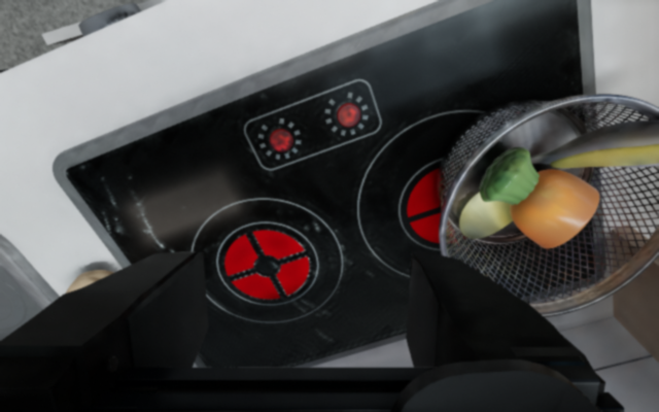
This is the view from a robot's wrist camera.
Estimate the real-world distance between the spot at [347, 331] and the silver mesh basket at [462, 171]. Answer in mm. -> 152
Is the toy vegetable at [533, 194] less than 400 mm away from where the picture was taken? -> yes
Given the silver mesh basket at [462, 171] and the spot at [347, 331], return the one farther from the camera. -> spot at [347, 331]
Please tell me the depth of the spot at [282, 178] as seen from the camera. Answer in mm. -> 216
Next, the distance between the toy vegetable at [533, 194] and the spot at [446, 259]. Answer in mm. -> 117
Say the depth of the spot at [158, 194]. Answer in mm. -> 218
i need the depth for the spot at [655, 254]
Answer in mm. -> 182
